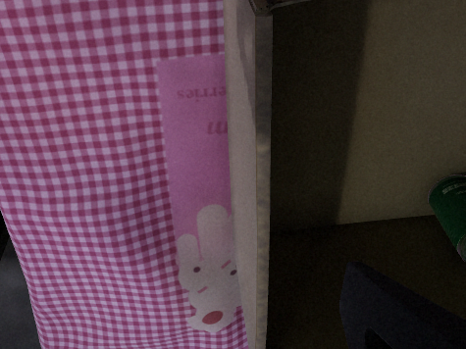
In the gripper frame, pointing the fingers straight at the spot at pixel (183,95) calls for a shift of 1.0 cm to the right and 2.2 cm down.
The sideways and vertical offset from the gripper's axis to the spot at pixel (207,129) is 2.3 cm to the right and 4.5 cm down.
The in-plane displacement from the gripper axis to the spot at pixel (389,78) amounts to 12.4 cm to the right and 1.6 cm down.
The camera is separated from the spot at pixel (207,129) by 29.9 cm.
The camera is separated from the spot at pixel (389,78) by 28.7 cm.
